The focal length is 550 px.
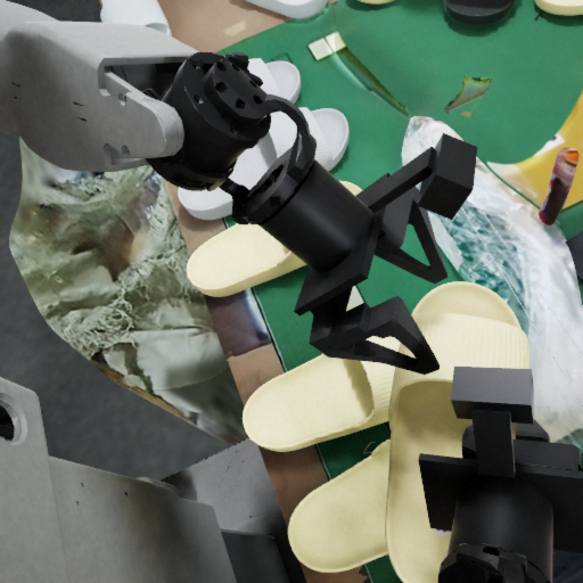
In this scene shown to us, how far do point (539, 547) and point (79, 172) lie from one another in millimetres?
1102

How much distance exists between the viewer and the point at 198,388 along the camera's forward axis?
2.926 ft

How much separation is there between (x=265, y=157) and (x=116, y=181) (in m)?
0.493

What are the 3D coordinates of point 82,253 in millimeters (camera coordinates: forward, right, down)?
(1032, -390, -71)

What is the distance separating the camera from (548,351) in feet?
1.905

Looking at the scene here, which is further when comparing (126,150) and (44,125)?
(44,125)

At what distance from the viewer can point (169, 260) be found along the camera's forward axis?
1.015m

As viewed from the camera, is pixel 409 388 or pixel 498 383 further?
pixel 409 388

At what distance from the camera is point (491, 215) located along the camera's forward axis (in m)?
0.684

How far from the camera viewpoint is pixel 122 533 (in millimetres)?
500

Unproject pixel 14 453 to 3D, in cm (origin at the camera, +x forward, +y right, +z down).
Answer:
(30.8, -15.4, 9.0)

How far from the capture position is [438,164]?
1.007 ft

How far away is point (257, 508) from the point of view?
3.556 feet

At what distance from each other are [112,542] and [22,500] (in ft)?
0.687

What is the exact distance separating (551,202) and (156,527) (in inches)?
22.13

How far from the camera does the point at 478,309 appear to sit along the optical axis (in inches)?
19.50

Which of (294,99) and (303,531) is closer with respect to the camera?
(303,531)
